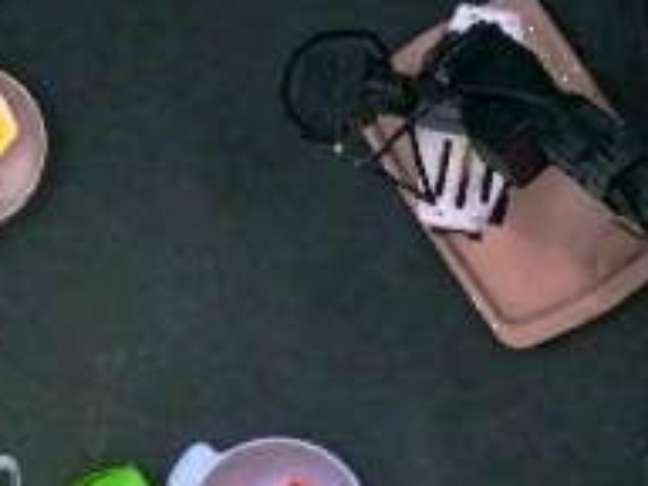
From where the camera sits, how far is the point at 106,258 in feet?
11.97

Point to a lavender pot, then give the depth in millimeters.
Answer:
(281,460), 3588 millimeters

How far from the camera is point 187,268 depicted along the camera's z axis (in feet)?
11.96

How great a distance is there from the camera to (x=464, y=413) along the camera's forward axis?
142.35 inches

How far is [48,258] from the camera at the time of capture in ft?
11.98

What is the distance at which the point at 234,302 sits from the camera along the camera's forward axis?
364.0 cm

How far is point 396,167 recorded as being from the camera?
3650 mm
